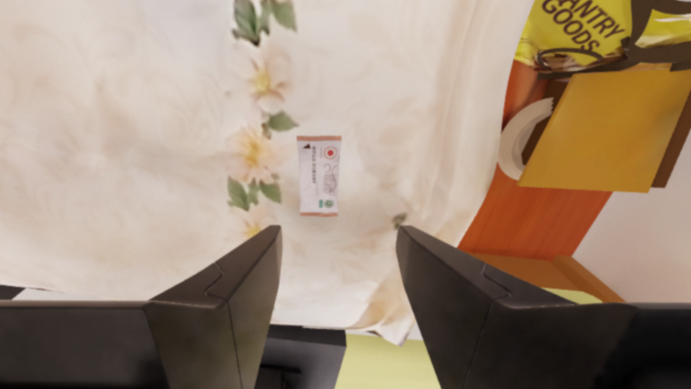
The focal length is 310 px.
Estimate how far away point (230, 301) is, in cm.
6.1
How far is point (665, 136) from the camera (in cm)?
70.8
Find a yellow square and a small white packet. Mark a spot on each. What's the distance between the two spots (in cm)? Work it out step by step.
Yellow square: at (647, 111), depth ≈ 68.3 cm
Small white packet: at (316, 181), depth ≈ 19.7 cm
Gap in the image plane ≈ 77.5 cm
Depth gap = 68.3 - 19.7 = 48.6 cm
Total distance = √(gap in the image plane² + depth gap²) = √(77.5² + 48.6²) = 91.5 cm
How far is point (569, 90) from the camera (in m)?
0.666
